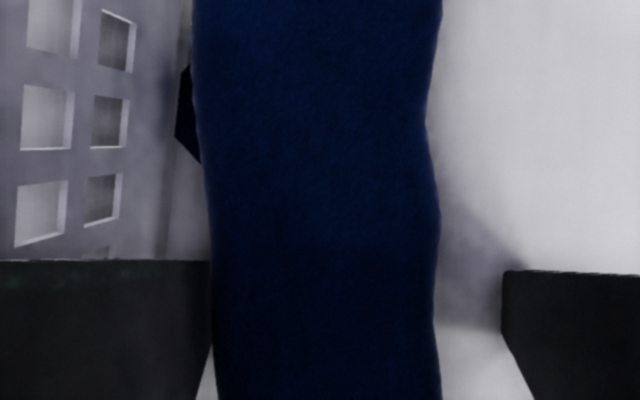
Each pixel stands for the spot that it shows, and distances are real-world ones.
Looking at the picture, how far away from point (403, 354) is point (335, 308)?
0.049 feet

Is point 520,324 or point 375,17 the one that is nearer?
point 375,17

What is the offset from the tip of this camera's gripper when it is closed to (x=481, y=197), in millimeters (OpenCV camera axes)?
(24, -10, 4)

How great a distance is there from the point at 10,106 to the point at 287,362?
2.06 inches

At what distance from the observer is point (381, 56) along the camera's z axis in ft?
0.209

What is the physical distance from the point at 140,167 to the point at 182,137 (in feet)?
0.039

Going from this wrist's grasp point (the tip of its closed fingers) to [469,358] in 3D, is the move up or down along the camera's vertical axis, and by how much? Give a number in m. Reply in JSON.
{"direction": "down", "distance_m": 0.025}

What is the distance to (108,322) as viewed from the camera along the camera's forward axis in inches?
1.81

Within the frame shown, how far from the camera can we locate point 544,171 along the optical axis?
91 mm

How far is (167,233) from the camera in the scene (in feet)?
0.310

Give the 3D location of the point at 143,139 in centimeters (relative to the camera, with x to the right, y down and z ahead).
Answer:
(-3.3, -1.1, 8.2)

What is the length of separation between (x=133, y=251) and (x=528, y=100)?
0.085 metres

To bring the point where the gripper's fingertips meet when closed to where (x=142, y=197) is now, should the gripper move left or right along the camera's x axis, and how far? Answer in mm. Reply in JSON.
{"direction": "left", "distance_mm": 44}

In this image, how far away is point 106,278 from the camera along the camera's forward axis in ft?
0.148

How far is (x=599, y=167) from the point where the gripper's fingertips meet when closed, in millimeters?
51

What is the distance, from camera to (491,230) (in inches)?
3.64

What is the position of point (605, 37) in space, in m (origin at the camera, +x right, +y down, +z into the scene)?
(0.057, -0.032, 0.087)

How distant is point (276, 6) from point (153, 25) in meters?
0.031

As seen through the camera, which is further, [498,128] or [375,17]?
[498,128]

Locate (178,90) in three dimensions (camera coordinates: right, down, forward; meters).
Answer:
(-0.029, -0.022, 0.090)

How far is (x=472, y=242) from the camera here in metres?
0.093

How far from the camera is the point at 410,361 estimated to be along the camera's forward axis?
7.4cm

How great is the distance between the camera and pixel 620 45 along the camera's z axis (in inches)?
3.43

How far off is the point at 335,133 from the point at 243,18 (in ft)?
0.068
